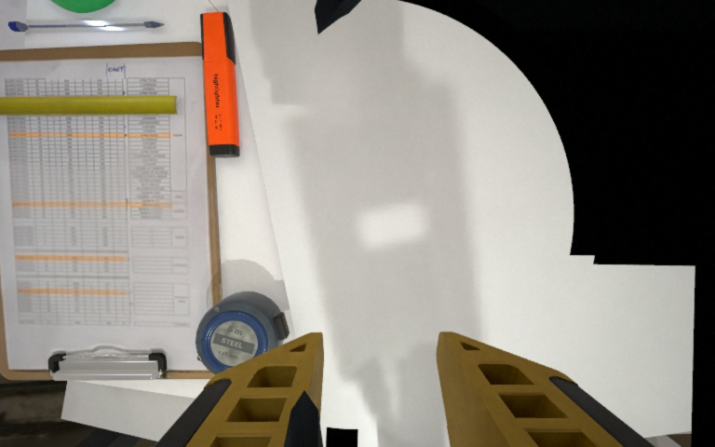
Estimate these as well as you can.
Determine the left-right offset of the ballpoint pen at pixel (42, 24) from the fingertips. 29.6 centimeters to the left.
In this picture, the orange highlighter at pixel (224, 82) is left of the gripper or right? Left.
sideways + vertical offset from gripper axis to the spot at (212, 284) 14.7 centimeters to the left, then 9.1 centimeters down.
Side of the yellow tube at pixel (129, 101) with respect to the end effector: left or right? Left.
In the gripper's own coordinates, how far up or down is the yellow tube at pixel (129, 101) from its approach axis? 6.7 centimeters up.
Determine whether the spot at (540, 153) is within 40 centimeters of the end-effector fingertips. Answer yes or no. Yes.
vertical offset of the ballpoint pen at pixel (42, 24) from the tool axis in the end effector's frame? 13.0 centimeters up.
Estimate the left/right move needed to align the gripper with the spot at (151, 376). 20.4 centimeters to the left.
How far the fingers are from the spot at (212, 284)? 22.6 centimeters.
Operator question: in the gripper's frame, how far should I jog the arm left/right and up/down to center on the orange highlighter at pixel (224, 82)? 12.4 centimeters to the left, then 8.3 centimeters up.
